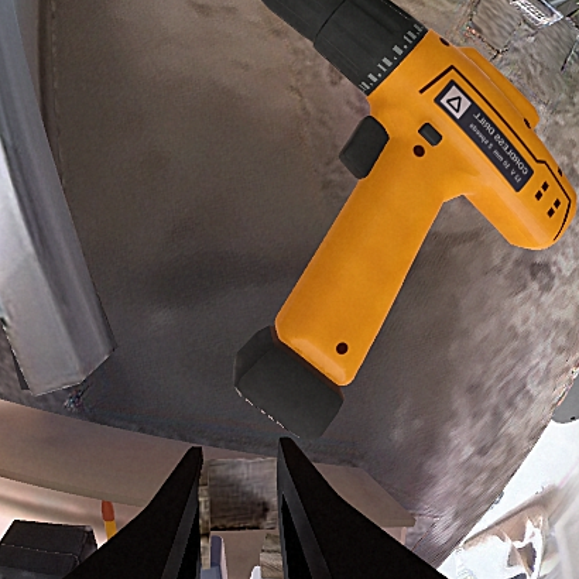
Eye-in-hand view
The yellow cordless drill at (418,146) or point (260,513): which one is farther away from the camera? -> the yellow cordless drill at (418,146)
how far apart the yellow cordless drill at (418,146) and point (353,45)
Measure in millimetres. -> about 51mm
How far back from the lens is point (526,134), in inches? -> about 6.6in
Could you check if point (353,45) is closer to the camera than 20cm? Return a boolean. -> true
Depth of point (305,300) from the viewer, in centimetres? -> about 17.9cm
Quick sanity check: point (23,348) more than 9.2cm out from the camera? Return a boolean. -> true
